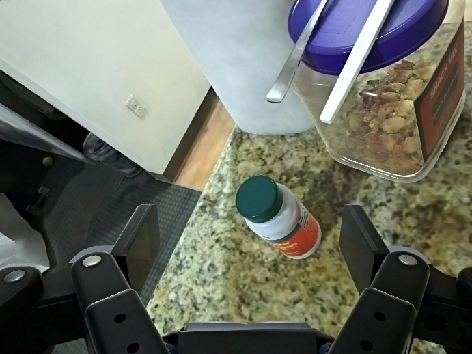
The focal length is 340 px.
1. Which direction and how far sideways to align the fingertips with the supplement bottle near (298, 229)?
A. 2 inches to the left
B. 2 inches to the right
B
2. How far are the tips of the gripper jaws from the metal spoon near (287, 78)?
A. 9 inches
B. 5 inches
B
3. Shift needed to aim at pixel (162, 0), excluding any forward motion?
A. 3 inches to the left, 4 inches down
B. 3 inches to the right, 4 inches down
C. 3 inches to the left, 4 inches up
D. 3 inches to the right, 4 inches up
C
